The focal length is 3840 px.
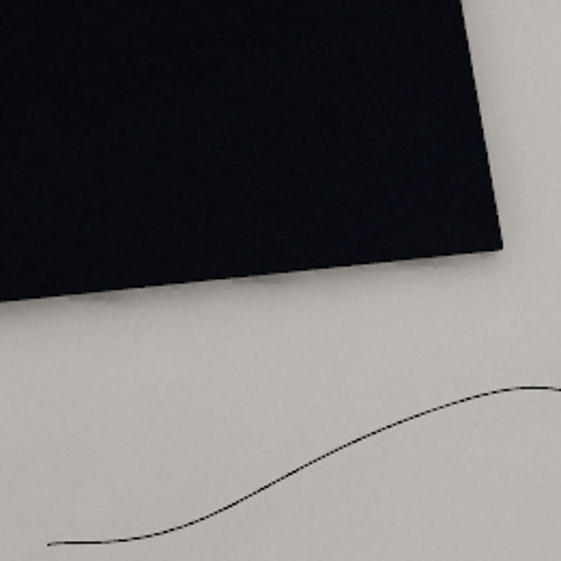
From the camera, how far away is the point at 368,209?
22.21 inches

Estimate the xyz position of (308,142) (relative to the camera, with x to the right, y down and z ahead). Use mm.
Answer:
(4, -20, 569)

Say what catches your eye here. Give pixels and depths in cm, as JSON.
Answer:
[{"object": "long dark fabric strip", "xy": [61, 112], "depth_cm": 57.2}]

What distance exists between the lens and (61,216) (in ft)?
1.848

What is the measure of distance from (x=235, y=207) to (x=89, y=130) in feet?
0.084

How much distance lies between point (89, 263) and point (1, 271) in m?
0.013

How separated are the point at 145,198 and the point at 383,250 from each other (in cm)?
3.6

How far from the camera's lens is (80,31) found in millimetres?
579

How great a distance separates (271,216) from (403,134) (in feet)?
0.078

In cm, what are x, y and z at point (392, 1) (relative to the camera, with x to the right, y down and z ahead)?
(1.7, -4.2, 58.2)

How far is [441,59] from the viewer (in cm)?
57.7

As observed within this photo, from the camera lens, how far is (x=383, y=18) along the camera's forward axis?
0.580 m

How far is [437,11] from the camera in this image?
22.86 inches

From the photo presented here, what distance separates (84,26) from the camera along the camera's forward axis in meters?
0.579

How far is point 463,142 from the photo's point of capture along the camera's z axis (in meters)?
0.570
